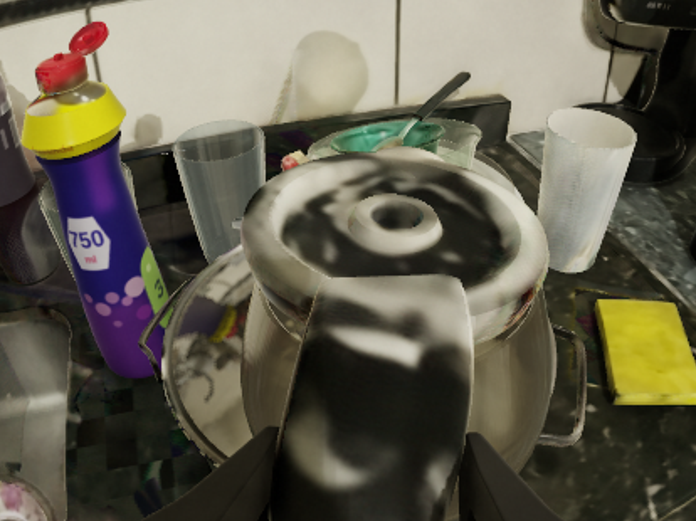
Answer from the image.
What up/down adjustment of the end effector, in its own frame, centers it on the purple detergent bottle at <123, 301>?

down by 11.3 cm

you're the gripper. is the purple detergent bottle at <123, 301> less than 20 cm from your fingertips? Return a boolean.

false

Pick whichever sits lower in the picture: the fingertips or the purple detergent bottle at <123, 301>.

the fingertips

